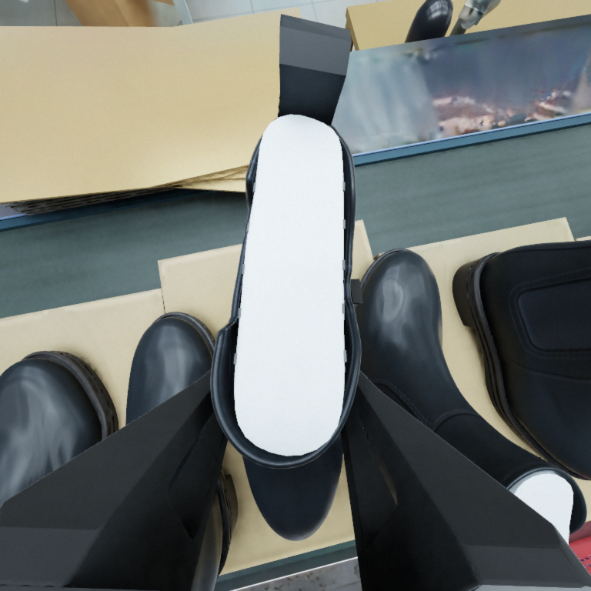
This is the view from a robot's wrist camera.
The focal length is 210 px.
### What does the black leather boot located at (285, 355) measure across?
47mm

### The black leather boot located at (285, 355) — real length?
250mm

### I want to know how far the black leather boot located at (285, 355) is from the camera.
56mm

